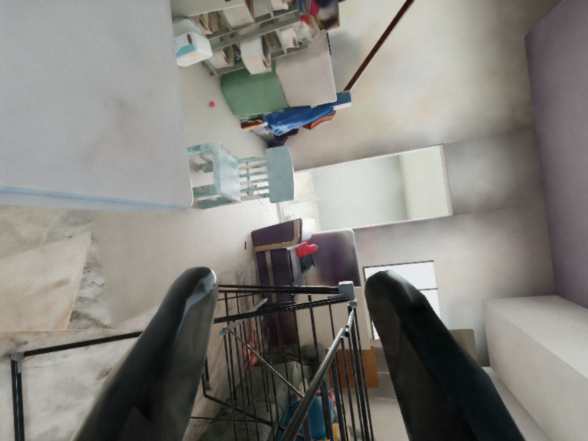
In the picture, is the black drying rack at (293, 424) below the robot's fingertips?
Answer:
Yes.
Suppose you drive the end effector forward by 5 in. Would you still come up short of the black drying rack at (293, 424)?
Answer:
no
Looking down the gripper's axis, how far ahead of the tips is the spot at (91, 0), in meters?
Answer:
Roughly 0.291 m ahead of the tips.
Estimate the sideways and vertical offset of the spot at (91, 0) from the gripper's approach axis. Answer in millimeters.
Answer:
In the gripper frame, pointing the fingers straight at the spot at (91, 0) calls for a shift of 221 mm to the left and 136 mm up.
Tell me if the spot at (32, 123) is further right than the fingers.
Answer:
no
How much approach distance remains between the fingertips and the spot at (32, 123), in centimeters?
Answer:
That'd be 14.5 cm.
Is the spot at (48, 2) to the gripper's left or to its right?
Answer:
Left, that's it.
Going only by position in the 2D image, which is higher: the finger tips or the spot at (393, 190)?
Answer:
The spot at (393, 190) is higher in the 2D image.
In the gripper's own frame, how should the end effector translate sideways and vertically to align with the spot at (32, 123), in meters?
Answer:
The in-plane displacement from the gripper axis to the spot at (32, 123) amounts to 0.212 m to the left and 0.035 m up.
